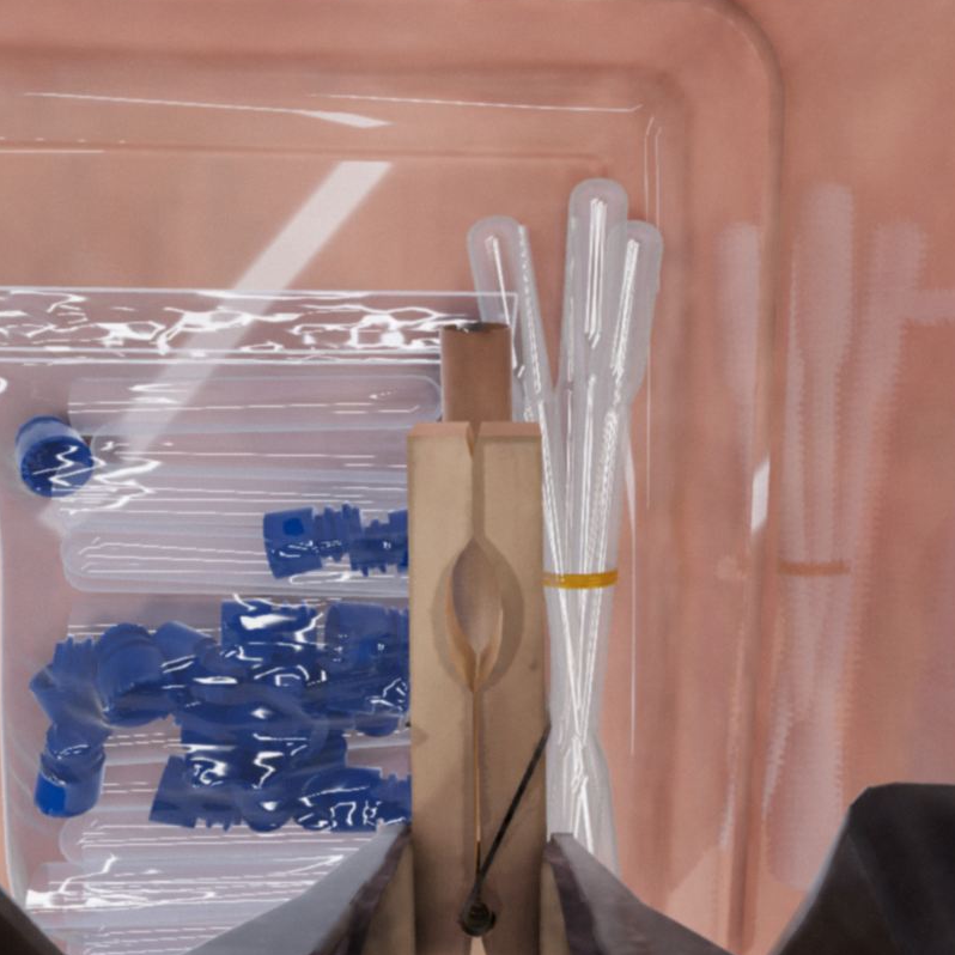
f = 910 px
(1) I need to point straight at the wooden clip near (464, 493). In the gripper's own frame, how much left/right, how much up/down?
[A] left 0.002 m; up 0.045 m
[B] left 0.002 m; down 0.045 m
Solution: A
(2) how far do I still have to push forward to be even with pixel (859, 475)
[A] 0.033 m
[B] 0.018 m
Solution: A
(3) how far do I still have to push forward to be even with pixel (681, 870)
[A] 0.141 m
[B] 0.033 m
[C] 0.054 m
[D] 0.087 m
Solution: C
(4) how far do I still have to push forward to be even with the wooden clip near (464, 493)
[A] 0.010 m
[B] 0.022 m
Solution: A
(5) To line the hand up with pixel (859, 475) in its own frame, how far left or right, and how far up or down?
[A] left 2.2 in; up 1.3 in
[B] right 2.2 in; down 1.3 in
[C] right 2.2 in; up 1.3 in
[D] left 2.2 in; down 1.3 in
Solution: C
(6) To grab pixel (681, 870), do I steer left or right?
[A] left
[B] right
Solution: B
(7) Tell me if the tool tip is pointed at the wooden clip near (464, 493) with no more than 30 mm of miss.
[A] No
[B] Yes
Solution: A
